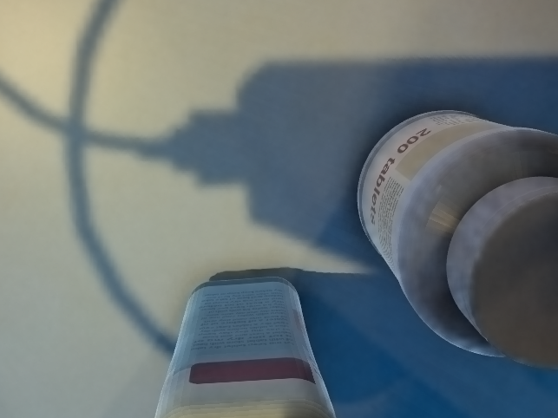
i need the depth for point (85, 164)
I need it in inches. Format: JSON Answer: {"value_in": 9.3}
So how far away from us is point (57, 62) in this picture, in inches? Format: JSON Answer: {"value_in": 9.0}
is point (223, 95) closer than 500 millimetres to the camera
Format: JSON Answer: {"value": true}
